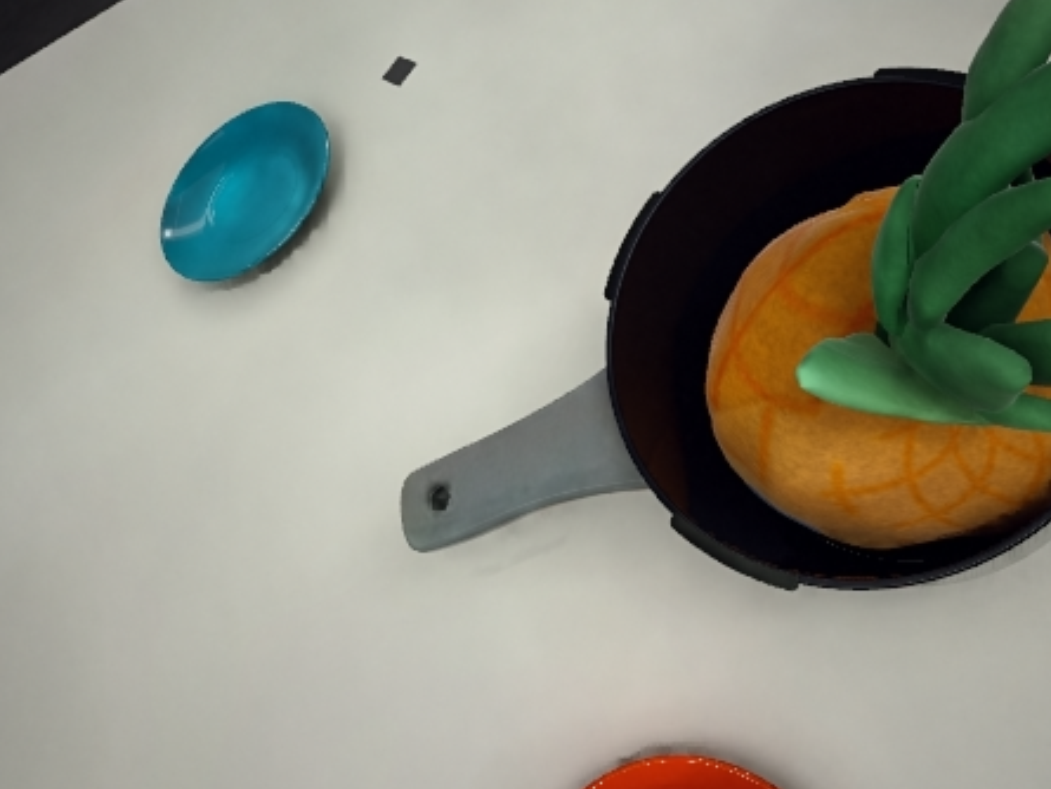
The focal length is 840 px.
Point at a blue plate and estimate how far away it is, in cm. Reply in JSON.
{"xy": [286, 154], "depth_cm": 40.9}
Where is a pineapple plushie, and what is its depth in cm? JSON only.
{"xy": [856, 372], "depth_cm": 12.8}
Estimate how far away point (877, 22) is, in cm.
31.6
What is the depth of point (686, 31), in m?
0.351
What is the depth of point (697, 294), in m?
0.240
